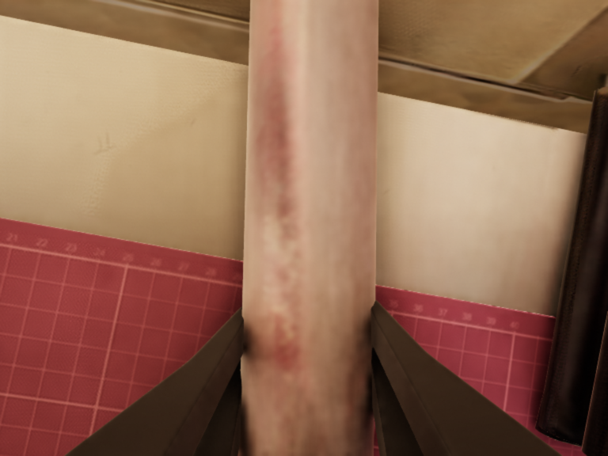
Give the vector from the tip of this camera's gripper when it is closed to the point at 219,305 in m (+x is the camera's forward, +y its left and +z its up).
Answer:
(0.010, 0.032, 0.001)

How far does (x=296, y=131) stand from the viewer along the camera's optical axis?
0.302 ft

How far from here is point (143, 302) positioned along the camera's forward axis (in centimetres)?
12.0

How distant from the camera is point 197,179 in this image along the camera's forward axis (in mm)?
127

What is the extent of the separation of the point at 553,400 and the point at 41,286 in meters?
0.189

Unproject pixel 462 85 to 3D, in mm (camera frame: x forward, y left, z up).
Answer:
(204, -97, 88)

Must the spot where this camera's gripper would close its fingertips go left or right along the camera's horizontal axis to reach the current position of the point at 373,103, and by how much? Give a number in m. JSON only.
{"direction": "right", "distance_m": 0.020}

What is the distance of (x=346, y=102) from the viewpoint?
95 millimetres

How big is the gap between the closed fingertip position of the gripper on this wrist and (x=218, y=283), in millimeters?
36

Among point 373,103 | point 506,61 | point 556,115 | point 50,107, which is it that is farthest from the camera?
point 556,115

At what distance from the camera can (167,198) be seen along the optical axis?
12.6 cm

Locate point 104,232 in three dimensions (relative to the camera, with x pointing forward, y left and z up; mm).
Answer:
(123, 74, -2)

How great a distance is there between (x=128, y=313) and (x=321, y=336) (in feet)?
0.244

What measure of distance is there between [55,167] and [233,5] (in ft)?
0.386

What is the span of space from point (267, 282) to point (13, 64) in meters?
0.128

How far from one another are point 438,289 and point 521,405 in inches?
2.15

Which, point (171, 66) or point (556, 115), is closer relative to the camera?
point (171, 66)

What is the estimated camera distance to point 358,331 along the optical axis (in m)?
0.093

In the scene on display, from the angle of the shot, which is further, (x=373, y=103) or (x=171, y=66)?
(x=171, y=66)

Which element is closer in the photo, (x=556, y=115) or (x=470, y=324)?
(x=470, y=324)

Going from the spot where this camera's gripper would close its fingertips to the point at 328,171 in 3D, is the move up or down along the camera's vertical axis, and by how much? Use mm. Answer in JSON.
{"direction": "up", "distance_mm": 45}

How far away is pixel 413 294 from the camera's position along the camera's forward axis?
128mm

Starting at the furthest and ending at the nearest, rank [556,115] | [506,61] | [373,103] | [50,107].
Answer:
[556,115]
[506,61]
[50,107]
[373,103]

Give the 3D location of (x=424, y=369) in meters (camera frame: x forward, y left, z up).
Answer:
(0.068, -0.025, -0.029)

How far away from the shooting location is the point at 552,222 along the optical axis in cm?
13.8

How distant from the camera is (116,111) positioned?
0.126m
